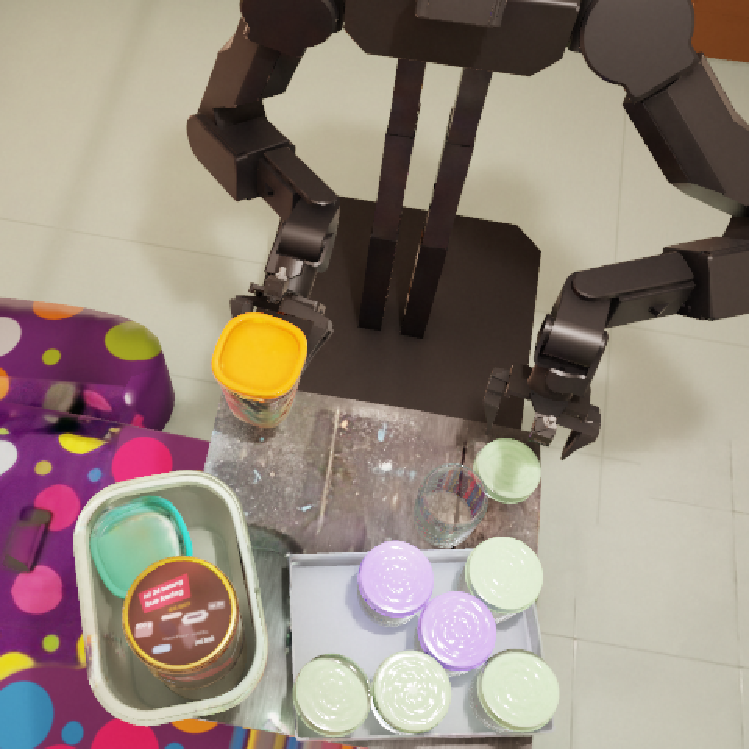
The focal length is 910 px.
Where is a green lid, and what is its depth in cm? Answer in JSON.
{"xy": [514, 579], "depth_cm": 114.6}
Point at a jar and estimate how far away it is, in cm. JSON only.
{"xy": [448, 515], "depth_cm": 131.5}
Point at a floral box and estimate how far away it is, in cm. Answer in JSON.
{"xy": [266, 415], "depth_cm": 124.3}
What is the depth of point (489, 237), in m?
2.094
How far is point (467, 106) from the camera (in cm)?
134.5
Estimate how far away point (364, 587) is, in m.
1.154
